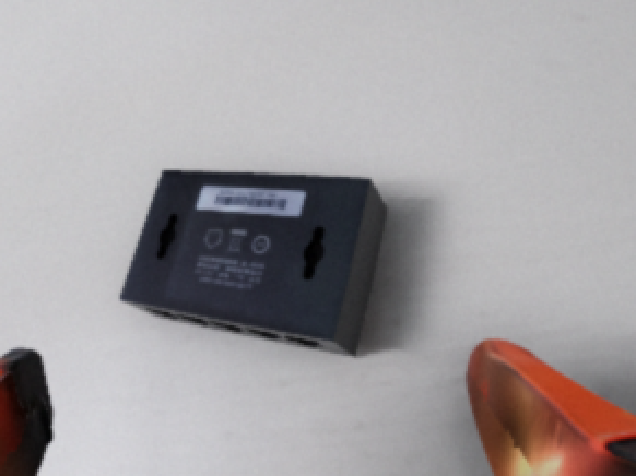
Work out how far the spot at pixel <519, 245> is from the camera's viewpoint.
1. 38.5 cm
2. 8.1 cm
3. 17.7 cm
3
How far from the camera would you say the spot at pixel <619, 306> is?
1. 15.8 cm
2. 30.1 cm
1
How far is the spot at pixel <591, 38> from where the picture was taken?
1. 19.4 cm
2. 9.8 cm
1
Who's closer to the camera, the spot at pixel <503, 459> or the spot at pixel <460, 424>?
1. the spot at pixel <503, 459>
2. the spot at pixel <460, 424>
1
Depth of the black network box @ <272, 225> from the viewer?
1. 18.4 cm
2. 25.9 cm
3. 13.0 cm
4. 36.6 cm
1
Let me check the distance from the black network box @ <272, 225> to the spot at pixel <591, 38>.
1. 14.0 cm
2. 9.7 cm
1
